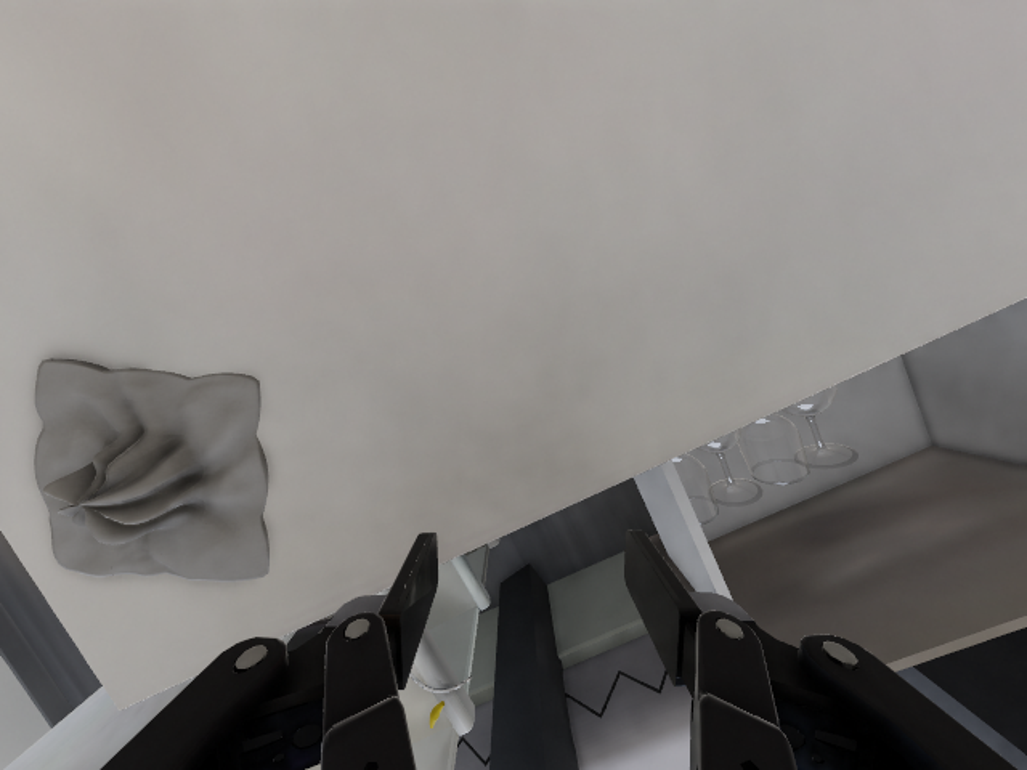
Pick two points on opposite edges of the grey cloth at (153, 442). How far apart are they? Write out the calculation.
Actual size ≈ 13.1 cm
Opposite edges: (148, 575), (156, 370)
Size in pixels = √((156 - 148)² + (575 - 370)²) = 205 px
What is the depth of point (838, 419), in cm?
37.8
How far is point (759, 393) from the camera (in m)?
0.187
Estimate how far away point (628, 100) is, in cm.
17.1
